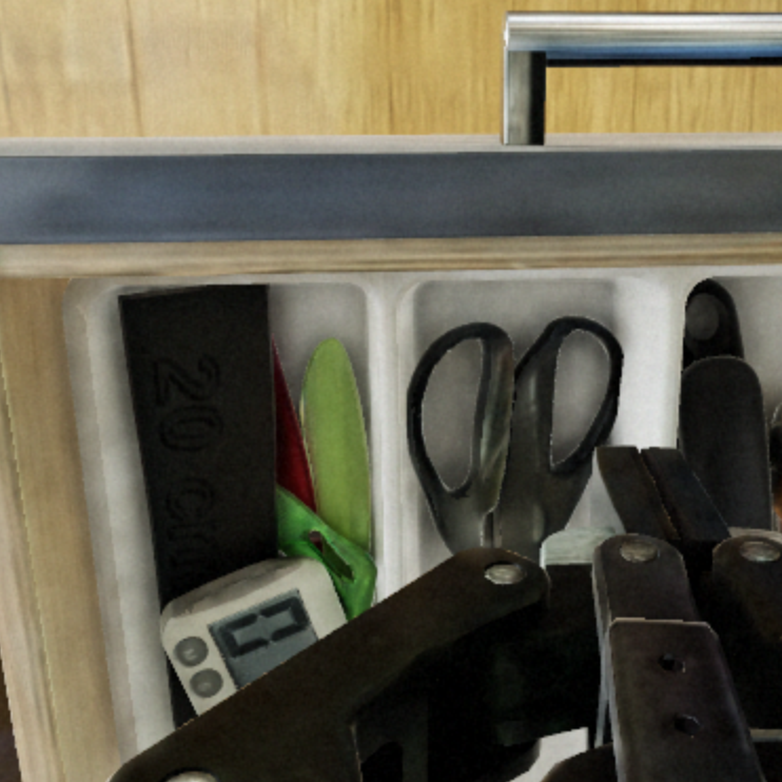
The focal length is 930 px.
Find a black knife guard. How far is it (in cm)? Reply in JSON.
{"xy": [218, 483], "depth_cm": 33.0}
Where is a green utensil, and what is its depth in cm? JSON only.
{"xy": [327, 403], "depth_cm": 34.0}
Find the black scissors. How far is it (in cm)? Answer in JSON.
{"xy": [490, 502], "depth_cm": 33.8}
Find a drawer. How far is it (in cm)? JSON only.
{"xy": [536, 184], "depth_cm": 21.9}
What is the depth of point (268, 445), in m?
0.332
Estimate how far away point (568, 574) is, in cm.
12.8
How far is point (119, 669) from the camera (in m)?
0.319
